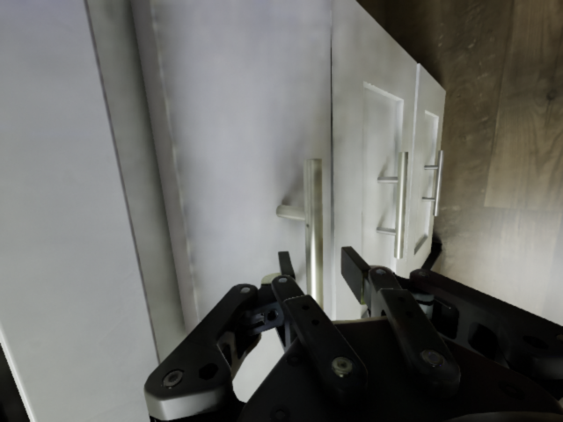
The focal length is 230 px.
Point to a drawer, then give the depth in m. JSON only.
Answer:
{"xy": [426, 147], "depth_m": 0.550}

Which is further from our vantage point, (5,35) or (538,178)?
(538,178)

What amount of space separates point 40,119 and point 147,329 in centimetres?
8.3

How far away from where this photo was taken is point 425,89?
0.45 meters

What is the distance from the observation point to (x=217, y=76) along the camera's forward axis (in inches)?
4.94

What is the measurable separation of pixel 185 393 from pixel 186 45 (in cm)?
13.9

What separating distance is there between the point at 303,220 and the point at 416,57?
0.85 meters

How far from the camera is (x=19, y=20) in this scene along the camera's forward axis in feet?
0.21

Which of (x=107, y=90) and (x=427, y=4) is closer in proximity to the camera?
(x=107, y=90)

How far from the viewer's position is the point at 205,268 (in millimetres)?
134

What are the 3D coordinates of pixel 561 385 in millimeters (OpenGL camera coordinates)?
(82, -51, -68)

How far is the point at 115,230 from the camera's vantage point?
8.6cm

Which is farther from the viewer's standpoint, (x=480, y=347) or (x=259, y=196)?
(x=259, y=196)

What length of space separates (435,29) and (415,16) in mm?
77

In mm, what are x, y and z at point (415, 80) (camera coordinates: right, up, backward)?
(232, 226, -403)

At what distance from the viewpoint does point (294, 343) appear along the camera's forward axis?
0.08m

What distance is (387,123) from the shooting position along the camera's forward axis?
35.0cm

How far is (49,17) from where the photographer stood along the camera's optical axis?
6.7 centimetres
